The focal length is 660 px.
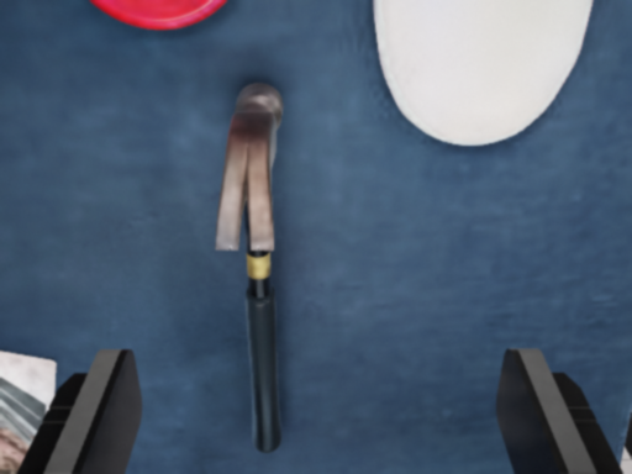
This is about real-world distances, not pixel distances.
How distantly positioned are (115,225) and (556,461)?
12.47 inches

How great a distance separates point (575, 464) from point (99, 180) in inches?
12.46

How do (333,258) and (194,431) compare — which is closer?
(333,258)

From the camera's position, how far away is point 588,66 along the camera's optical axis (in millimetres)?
344

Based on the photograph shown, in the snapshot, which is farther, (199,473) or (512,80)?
(199,473)

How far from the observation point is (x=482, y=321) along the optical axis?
16.33 inches

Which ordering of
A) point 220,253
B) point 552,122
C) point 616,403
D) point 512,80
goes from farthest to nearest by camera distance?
point 616,403 > point 220,253 > point 552,122 > point 512,80

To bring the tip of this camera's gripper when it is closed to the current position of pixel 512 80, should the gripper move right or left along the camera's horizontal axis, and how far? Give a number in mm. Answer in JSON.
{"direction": "right", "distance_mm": 100}

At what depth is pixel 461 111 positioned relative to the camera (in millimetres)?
344

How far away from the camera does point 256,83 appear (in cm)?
34.3

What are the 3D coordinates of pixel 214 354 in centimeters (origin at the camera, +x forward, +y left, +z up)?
(42.8, 6.6, -7.7)

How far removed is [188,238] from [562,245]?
0.222 m

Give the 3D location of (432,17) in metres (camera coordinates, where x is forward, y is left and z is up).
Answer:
(0.323, -0.057, 0.108)

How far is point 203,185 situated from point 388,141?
10.8cm

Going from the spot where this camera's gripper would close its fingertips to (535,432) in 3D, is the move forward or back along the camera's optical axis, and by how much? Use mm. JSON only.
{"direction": "back", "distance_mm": 29}

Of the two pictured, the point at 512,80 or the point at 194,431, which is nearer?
the point at 512,80

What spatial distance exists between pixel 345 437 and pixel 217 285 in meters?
0.146

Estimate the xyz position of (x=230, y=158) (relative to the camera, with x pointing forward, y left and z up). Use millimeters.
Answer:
(290, 38, 35)

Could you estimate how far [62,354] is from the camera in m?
0.429

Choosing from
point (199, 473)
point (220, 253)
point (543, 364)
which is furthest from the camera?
point (199, 473)

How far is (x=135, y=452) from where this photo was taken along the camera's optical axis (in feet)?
1.529

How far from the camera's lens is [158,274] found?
15.83 inches

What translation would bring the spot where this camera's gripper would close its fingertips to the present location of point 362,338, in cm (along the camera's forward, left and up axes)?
(26.1, -2.9, -3.5)

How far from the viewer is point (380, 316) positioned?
414mm

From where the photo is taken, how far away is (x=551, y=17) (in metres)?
0.323

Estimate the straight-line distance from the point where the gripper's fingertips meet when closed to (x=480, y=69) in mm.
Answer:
224

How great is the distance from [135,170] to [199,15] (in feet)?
0.323
